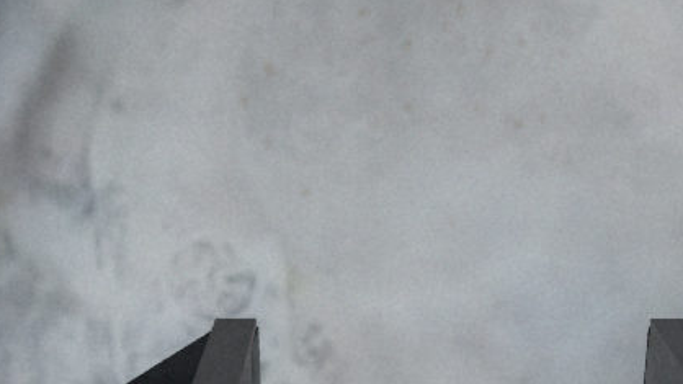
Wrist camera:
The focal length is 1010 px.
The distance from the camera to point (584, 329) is 211 mm.
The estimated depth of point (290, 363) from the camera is 213 mm.
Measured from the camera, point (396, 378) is 213 mm away.
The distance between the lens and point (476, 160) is 203 mm.
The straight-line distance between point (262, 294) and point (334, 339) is 18 mm.
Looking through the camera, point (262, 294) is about 210 mm away.
